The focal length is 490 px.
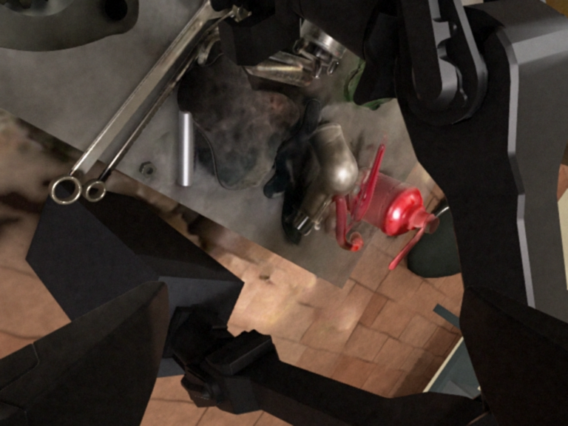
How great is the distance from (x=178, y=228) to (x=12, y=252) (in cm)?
29.3

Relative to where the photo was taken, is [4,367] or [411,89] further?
[411,89]

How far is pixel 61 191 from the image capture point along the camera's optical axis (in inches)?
28.89

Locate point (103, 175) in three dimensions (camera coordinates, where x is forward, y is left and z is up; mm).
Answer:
(447, 166, 34)

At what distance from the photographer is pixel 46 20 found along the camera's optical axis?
0.200 m

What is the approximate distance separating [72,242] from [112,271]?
0.117m

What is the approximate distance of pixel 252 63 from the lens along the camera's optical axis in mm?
349

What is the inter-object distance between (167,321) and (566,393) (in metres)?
0.076

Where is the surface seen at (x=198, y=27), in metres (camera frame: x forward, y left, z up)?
(0.455, 0.080, 0.173)

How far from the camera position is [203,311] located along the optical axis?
0.592m

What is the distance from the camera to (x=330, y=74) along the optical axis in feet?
1.885

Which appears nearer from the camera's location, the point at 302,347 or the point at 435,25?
the point at 435,25

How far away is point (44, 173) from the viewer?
0.744m

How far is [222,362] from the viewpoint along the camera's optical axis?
48.7cm

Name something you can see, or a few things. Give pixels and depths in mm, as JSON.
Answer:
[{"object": "small silver spanner", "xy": [166, 92], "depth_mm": 457}, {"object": "red canister", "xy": [390, 199], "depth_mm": 673}, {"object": "silver elbow pipe", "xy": [325, 189], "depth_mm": 612}, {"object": "dark crumpled rag", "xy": [220, 104], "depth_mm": 485}]

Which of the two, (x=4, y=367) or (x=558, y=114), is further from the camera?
(x=558, y=114)

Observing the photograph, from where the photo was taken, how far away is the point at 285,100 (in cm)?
54.9

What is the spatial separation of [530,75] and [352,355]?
5.141 feet
